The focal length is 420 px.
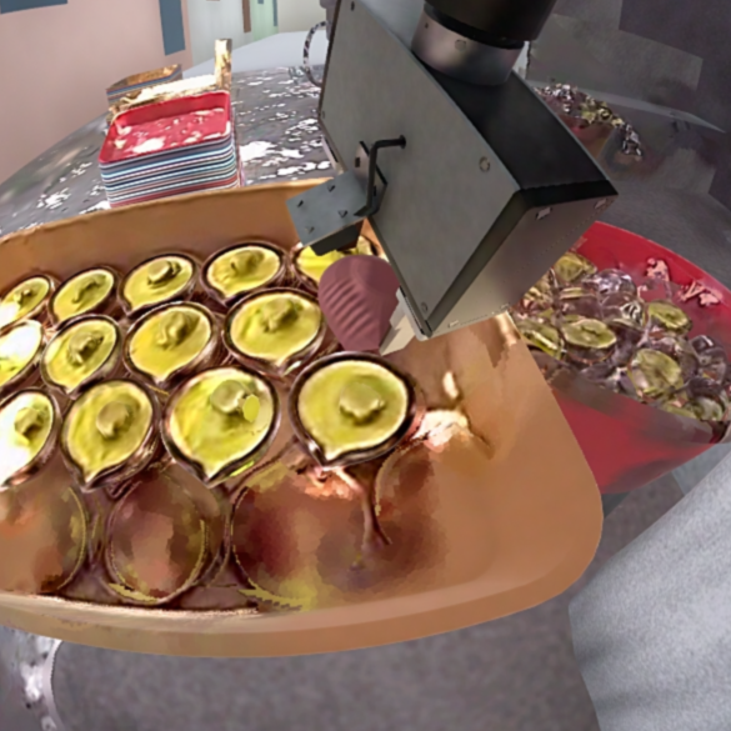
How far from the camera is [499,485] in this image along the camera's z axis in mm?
197

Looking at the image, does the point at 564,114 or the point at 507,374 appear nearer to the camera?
the point at 507,374

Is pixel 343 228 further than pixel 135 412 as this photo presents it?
No

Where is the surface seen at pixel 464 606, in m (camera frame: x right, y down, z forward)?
(0.030, 0.078, 0.117)

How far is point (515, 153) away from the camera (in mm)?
100

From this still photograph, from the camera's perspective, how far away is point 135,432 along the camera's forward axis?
0.210 m

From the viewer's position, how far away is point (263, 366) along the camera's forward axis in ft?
0.789

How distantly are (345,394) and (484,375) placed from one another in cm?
7.3

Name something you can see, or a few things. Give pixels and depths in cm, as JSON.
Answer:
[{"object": "yellow-green lamp", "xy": [113, 450], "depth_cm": 20.2}, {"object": "yellow-green filled cup", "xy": [233, 445], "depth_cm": 20.8}]

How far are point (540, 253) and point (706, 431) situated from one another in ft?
0.804

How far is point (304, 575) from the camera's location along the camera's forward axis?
187 millimetres

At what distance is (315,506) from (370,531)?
0.103 feet

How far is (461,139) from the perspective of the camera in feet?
0.344

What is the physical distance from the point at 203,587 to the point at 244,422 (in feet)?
0.296

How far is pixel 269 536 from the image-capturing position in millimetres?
200

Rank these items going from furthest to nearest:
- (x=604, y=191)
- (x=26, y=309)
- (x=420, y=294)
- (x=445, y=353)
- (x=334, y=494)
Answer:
1. (x=26, y=309)
2. (x=445, y=353)
3. (x=334, y=494)
4. (x=420, y=294)
5. (x=604, y=191)

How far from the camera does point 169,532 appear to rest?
0.198 m

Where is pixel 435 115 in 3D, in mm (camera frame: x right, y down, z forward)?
(21, -76, 111)
